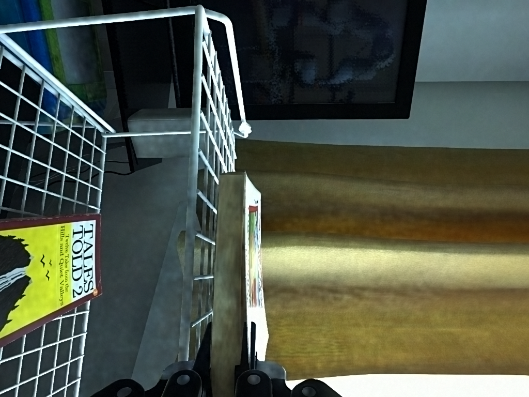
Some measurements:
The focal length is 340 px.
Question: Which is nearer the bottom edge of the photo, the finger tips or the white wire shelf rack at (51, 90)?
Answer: The finger tips

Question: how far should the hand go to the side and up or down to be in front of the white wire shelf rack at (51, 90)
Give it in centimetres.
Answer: 21.7cm left and 15.1cm up

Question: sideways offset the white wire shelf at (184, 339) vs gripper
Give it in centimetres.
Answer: 3.0cm left

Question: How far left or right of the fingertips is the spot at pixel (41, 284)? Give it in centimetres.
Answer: 20.2cm left

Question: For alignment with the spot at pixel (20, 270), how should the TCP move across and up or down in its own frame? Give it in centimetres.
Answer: 20.3cm left and 1.8cm down

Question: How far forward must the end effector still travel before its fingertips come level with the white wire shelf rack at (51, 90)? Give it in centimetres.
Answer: About 23.4cm

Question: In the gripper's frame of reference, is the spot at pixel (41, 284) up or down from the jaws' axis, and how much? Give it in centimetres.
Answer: 4.1cm down

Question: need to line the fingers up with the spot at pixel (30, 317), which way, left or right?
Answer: Left

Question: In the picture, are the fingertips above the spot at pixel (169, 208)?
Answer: No

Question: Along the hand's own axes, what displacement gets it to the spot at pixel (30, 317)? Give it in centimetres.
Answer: 20.2cm left, 6.6cm down and 14.3cm forward

